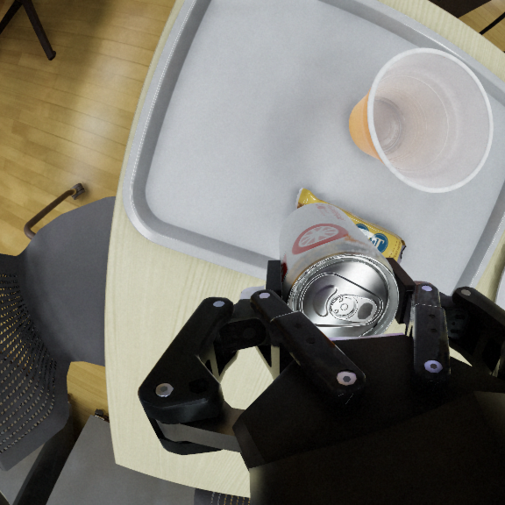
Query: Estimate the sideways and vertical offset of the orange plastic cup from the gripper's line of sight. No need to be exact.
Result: Translate 10 centimetres to the right and 9 centimetres up.
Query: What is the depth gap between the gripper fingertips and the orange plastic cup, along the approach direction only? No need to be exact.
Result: Something like 7 centimetres.
